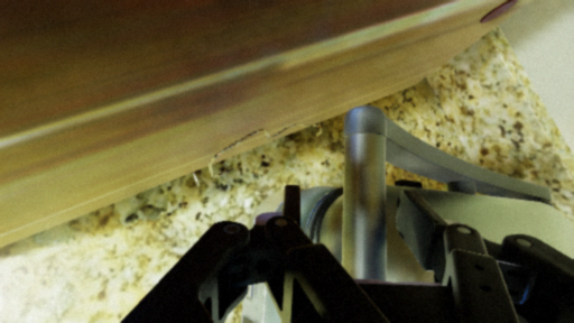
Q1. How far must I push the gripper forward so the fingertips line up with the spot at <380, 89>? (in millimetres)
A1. 182 millimetres.

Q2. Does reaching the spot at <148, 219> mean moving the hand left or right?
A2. Left.

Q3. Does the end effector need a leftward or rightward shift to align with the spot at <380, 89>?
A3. Right.

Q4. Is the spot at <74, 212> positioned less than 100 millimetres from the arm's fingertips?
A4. No.

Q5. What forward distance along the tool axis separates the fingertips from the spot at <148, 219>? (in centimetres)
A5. 12.1 centimetres.

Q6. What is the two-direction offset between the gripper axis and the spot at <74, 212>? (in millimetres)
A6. Left: 201 millimetres, down: 46 millimetres.

